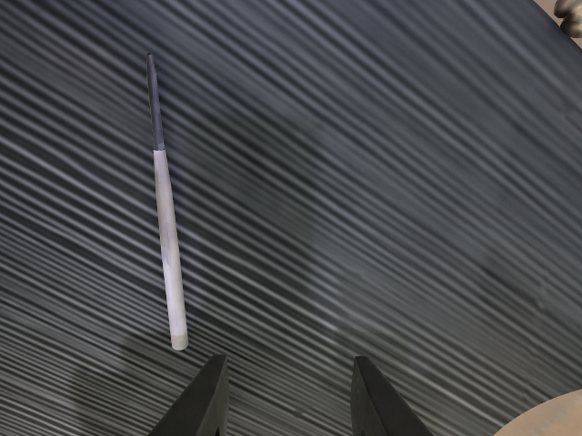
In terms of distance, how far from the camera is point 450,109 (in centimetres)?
9.8

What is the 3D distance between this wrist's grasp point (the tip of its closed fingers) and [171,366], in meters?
0.039

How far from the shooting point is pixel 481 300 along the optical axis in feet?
0.398

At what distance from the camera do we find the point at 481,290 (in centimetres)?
12.0

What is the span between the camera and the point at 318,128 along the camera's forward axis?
99 mm

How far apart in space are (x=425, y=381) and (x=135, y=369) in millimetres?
81

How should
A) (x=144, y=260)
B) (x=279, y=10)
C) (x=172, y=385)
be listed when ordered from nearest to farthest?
(x=279, y=10) < (x=144, y=260) < (x=172, y=385)

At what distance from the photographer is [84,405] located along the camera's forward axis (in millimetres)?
136

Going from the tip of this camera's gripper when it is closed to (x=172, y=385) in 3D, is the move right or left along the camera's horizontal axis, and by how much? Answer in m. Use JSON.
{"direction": "left", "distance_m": 0.033}

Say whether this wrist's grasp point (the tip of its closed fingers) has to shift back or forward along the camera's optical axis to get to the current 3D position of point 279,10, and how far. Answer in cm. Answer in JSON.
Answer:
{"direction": "back", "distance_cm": 2.0}

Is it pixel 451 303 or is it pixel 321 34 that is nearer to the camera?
pixel 321 34

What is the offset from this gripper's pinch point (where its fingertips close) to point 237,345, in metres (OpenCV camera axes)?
(-0.014, -0.002, 0.019)

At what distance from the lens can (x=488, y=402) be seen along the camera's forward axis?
5.50 inches

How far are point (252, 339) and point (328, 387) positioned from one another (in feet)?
0.092

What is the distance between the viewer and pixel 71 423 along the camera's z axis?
5.49 inches

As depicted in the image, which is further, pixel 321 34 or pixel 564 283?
pixel 564 283

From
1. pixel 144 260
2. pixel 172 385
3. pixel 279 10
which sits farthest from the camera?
pixel 172 385

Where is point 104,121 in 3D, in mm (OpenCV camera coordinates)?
(-38, -20, 97)

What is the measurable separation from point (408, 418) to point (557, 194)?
6.3cm

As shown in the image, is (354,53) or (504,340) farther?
(504,340)

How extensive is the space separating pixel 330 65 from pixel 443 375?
9.1 cm

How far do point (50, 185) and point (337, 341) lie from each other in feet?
0.262

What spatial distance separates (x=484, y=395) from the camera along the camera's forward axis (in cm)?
13.8

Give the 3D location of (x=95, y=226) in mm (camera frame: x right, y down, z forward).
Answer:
(-45, 2, 108)

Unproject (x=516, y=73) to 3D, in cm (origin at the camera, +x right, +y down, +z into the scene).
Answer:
(4.4, -2.9, 9.4)

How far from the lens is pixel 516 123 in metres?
0.099

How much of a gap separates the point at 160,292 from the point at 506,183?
85 mm
